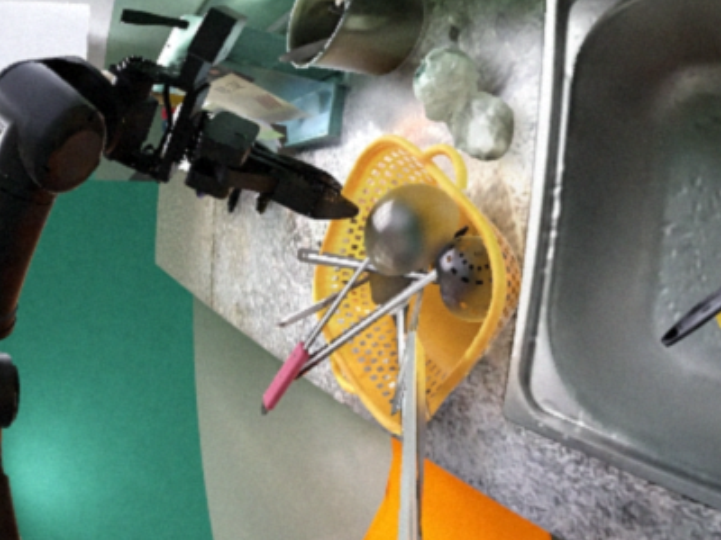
Depth to the small silver slotted ladle at x=458, y=292, please.
a) 77 cm
b) 35 cm
b
What's the camera depth reading for the spot at pixel x=554, y=116?
a) 159 cm
b) 74 cm
c) 34 cm
c
Which has the larger distance to the camera, the spot at pixel x=13, y=103 or the spot at pixel x=619, y=276?
a) the spot at pixel x=13, y=103
b) the spot at pixel x=619, y=276
b
What's the depth to the spot at pixel x=521, y=391?
a) 21 cm
b) 36 cm
c) 63 cm
b
So how far away from us is the spot at pixel x=413, y=261 in this picture?
a) 77 cm
b) 39 cm
b
How far does the spot at pixel x=628, y=26 lie from the point of view of this shot?
a) 20 cm
b) 30 cm
c) 8 cm
d) 13 cm
b
What distance separates the spot at pixel x=633, y=427 from the camera?
a) 29 cm
b) 19 cm
a
